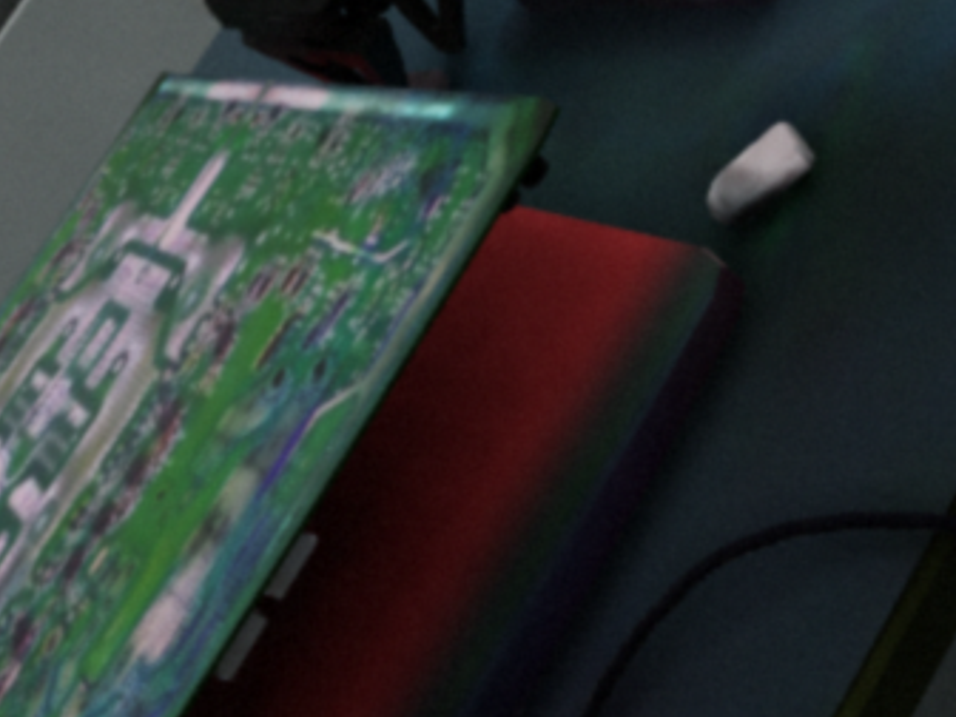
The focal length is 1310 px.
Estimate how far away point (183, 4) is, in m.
0.89
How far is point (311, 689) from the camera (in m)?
0.40
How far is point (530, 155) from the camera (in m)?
0.34
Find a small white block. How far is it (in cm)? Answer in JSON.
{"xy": [781, 157], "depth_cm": 38.6}
